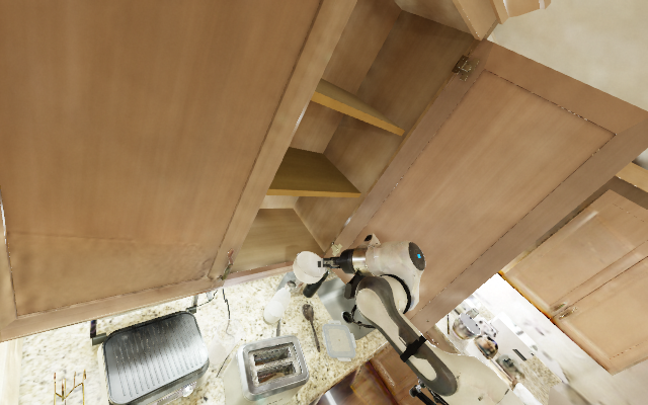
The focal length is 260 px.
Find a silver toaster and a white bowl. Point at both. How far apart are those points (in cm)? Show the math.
Silver toaster: at (239, 383), depth ≈ 85.0 cm
White bowl: at (306, 267), depth ≈ 87.1 cm
Gap across the image ≈ 43.7 cm
Depth gap = 87.1 - 85.0 = 2.1 cm
Distance = sqrt(gap across the image^2 + depth gap^2) = sqrt(43.7^2 + 2.1^2) = 43.8 cm
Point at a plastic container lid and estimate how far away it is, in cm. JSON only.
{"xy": [334, 348], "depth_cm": 130.9}
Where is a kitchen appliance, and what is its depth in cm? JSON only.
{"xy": [178, 354], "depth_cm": 90.2}
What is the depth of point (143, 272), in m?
0.53
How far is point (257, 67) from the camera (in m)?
0.39
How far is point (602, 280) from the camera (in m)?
1.52
